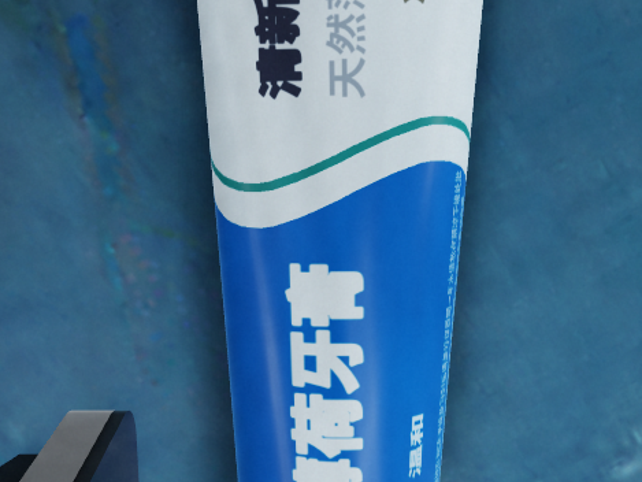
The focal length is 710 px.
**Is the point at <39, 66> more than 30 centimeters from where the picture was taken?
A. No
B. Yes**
A

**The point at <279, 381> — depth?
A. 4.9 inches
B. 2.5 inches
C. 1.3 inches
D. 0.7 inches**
A

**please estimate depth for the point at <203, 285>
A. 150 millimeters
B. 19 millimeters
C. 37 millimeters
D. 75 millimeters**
A

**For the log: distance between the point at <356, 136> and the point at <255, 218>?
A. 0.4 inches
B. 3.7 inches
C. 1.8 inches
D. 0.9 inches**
D

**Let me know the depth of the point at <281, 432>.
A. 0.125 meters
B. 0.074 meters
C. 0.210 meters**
A

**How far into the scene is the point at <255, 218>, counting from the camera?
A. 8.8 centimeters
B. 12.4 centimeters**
B

